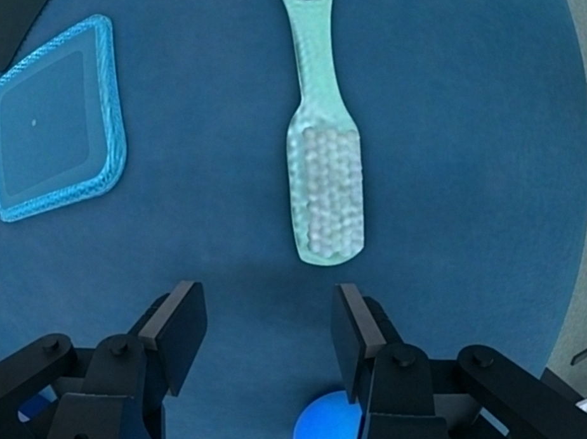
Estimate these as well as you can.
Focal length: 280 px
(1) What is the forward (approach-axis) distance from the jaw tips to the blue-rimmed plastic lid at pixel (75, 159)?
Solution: That'd be 0.048m.
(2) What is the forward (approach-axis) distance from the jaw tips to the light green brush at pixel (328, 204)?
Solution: That'd be 0.038m.
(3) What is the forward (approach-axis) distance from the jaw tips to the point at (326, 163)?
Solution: That'd be 0.039m.
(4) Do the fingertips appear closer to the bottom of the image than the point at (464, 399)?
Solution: No.
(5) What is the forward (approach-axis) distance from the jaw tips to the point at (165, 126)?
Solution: That'd be 0.056m.
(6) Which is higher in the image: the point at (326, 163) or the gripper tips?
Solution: The point at (326, 163) is higher in the image.
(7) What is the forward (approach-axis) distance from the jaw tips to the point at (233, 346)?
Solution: That'd be 0.049m.
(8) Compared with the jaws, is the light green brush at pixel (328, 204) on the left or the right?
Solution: right
